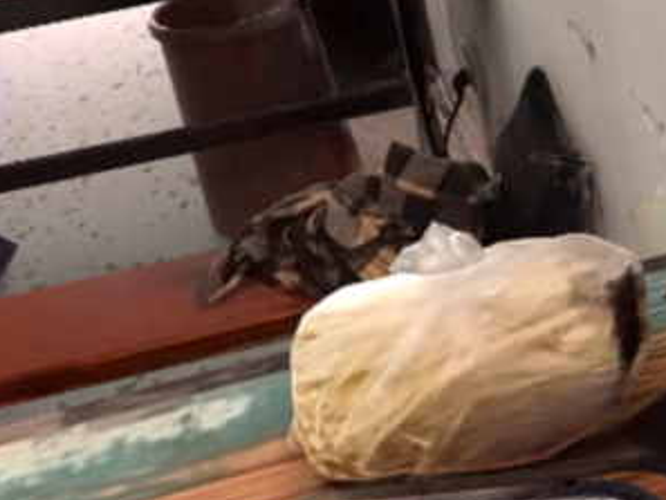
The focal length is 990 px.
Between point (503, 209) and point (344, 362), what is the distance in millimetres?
716

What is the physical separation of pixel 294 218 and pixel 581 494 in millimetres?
849

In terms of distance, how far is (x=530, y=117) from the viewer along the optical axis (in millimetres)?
1188

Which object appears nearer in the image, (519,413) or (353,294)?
(519,413)

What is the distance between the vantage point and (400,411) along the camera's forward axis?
43.6cm

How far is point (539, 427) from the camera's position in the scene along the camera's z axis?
0.422 meters

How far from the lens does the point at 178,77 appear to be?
2.051 meters

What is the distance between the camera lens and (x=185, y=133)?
1832 mm

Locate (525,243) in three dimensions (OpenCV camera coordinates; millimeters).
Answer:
(90, -3, 464)

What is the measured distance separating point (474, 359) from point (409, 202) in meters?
0.677

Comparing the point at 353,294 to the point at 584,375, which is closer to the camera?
the point at 584,375

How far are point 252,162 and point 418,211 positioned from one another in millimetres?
1019

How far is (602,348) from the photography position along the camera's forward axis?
42.2 centimetres

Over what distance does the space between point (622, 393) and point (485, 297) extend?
75mm

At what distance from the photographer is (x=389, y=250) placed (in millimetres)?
1102

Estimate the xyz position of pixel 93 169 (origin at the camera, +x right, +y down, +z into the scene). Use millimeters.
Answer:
(-412, -143, 1861)

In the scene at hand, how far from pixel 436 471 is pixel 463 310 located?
77 mm

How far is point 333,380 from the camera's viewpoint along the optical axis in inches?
18.18

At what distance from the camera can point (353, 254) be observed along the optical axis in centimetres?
111.1

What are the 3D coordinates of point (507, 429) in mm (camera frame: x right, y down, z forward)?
(75, 77, 423)
